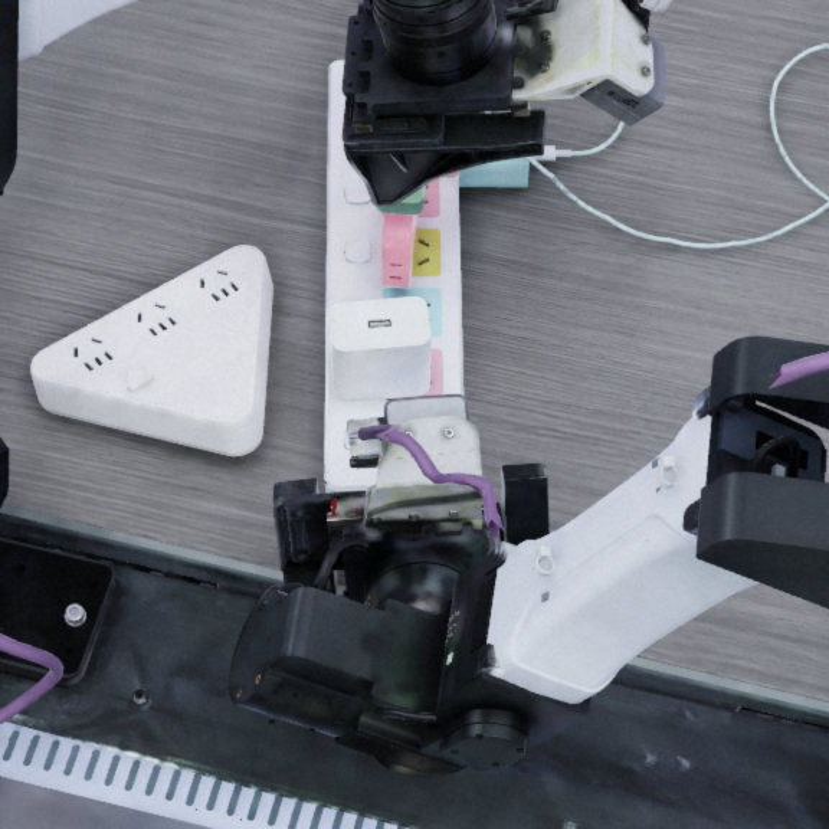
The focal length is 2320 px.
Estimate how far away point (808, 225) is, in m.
1.428
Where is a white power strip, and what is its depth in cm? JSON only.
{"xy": [169, 392], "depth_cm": 128.8}
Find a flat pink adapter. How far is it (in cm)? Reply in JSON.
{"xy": [393, 245], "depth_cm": 130.3}
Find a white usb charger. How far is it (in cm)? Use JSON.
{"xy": [389, 341], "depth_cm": 126.5}
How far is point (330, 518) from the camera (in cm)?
116.9
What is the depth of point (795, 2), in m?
1.517
